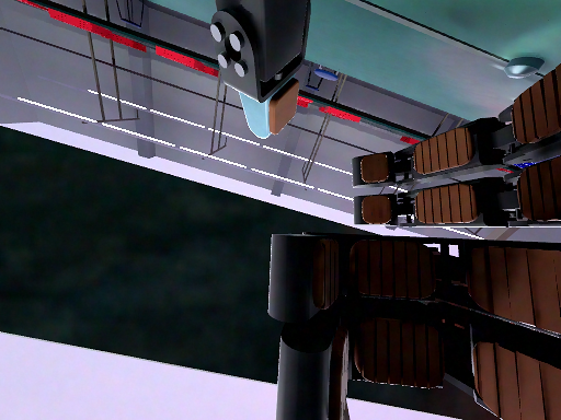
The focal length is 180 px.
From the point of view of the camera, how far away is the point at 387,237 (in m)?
0.062

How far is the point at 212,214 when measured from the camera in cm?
43.2

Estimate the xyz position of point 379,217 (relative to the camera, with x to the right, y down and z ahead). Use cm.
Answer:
(6.1, 0.4, 11.1)

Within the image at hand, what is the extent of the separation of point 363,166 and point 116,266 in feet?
1.136

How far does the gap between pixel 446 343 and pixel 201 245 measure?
0.351 m

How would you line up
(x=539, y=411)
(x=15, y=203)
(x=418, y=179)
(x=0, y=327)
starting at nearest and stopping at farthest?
(x=539, y=411), (x=418, y=179), (x=0, y=327), (x=15, y=203)

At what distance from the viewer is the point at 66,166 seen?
42.6cm

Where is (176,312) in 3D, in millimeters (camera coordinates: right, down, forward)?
(-136, 134, 238)

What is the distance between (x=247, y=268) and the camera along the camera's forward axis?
12.98 inches

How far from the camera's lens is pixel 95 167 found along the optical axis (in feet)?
1.497

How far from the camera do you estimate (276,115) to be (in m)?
0.076

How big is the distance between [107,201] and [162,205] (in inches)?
3.72

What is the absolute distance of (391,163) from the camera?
11.2 centimetres

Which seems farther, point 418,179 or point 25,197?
point 25,197

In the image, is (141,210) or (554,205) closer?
(554,205)

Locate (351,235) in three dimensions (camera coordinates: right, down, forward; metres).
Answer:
(0.025, 0.009, 0.063)

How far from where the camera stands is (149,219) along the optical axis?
1.188 ft

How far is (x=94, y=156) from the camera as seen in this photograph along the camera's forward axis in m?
0.498

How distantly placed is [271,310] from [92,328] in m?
0.280

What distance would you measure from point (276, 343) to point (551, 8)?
533mm

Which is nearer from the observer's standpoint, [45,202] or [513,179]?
[513,179]

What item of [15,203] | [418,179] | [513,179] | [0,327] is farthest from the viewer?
[15,203]
